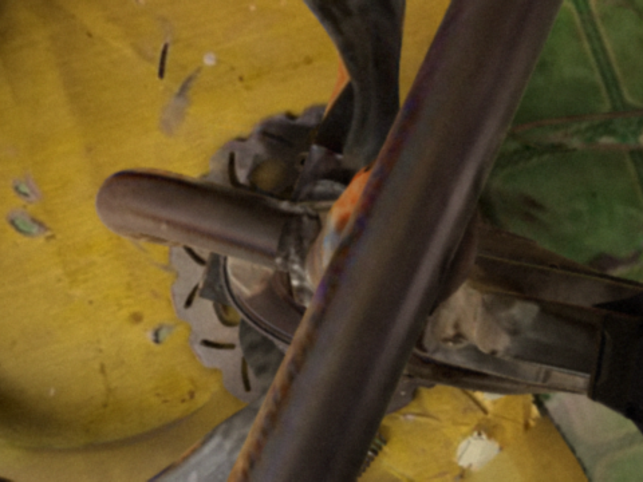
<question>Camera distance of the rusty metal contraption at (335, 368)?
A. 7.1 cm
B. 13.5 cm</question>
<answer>A</answer>
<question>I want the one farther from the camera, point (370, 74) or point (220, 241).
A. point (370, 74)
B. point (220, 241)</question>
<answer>A</answer>
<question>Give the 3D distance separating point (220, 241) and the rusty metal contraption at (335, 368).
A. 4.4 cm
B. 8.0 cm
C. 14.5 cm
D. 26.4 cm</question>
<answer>C</answer>
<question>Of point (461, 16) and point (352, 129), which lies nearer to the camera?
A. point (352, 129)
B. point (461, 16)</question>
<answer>B</answer>
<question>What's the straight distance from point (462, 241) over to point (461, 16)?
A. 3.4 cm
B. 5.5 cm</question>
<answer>A</answer>
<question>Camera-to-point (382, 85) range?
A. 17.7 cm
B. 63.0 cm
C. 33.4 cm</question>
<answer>C</answer>
